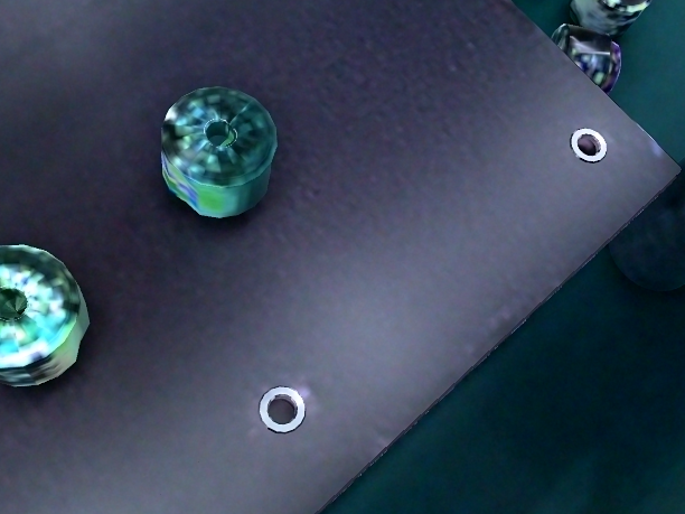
How far from the camera would you say the point at (x=265, y=199) is? -> About 144 mm.
How far from the camera would you say the point at (x=458, y=448) is? -> About 173 mm.
How far from the camera would you say the small green cylinder near (x=212, y=160) is? -> About 126 mm.
